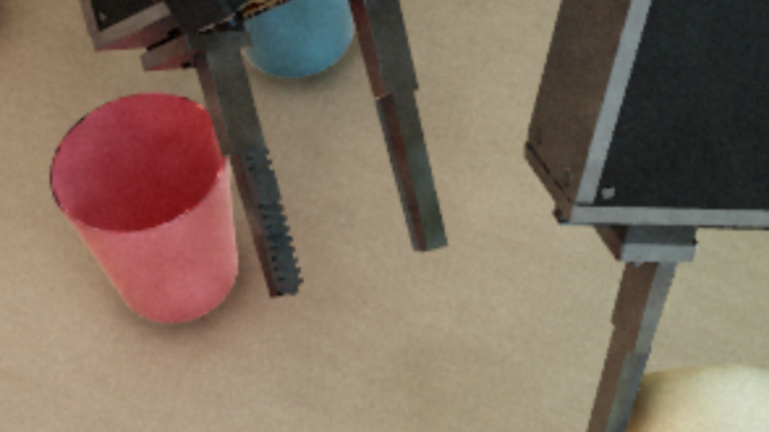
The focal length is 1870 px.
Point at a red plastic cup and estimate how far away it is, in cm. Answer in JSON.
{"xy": [166, 205], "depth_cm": 85.6}
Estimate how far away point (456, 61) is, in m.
0.892
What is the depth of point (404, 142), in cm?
64.7
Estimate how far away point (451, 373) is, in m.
0.805
